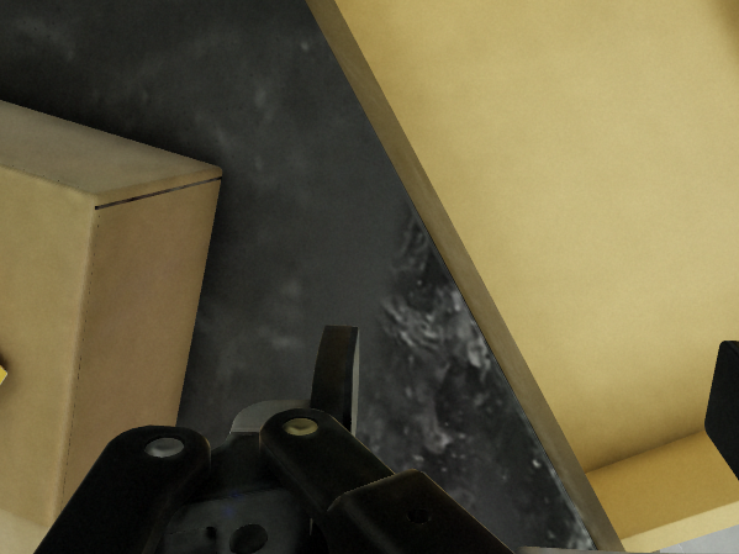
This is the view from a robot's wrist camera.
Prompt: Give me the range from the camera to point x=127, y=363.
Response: 287 mm

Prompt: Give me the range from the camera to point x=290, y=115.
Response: 296 mm

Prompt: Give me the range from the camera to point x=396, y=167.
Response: 293 mm

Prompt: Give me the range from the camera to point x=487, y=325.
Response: 308 mm

